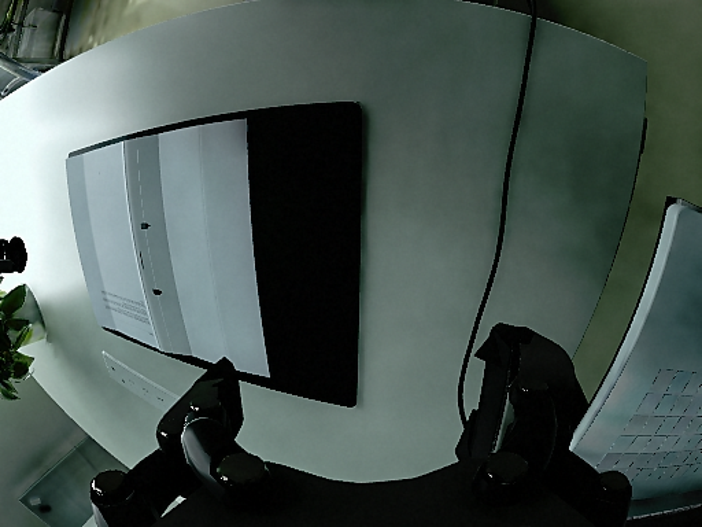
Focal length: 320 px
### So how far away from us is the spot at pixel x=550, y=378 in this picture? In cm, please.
The camera is 7.2 cm from the spot at pixel x=550, y=378.

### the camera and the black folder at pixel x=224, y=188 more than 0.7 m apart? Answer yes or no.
no

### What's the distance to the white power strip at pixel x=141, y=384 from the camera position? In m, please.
About 0.487 m.

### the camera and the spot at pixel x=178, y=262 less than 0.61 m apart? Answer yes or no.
yes

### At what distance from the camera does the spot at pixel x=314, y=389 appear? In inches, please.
The spot at pixel x=314, y=389 sits about 14.2 in away.

